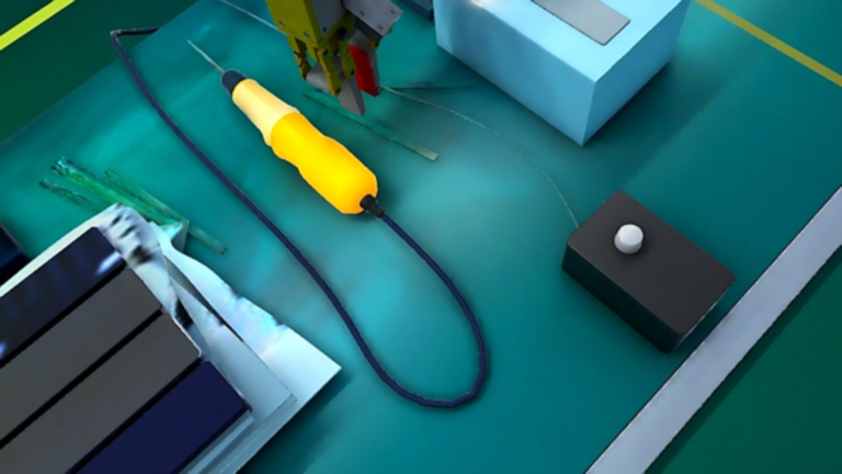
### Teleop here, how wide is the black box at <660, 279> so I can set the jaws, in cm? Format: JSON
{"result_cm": 11.0}

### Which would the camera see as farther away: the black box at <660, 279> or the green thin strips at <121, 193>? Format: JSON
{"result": "green thin strips"}

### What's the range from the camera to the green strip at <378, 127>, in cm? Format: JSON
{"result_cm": 65.3}

